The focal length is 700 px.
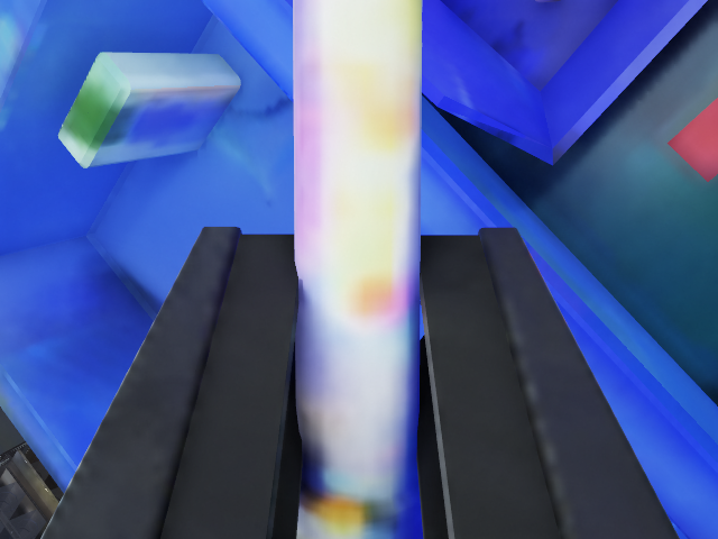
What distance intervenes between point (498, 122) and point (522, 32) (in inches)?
1.92

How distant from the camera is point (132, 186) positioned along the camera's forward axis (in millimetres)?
291

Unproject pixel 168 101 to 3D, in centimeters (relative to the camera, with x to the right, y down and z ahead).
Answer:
(-6.1, -5.4, 22.5)

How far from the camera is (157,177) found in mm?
283

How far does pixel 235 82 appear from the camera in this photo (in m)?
0.246

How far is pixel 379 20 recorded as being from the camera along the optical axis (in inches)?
2.59

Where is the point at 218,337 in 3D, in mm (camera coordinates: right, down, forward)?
(-14, 7, 68)

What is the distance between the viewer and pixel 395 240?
0.237 ft

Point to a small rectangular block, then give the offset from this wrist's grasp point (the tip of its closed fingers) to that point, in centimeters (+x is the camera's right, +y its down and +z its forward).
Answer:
(165, 117), offset (-6.4, -5.6, 14.4)

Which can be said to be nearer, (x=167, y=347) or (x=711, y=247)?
(x=167, y=347)

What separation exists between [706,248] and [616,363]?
0.073 metres

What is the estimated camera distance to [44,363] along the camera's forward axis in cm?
25.9

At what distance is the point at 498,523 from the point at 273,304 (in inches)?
1.26

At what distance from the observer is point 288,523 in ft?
0.232

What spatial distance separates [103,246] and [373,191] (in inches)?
10.46

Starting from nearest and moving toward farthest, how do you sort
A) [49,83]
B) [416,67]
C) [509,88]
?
[416,67], [509,88], [49,83]

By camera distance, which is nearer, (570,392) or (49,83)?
(570,392)

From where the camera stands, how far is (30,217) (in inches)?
10.64
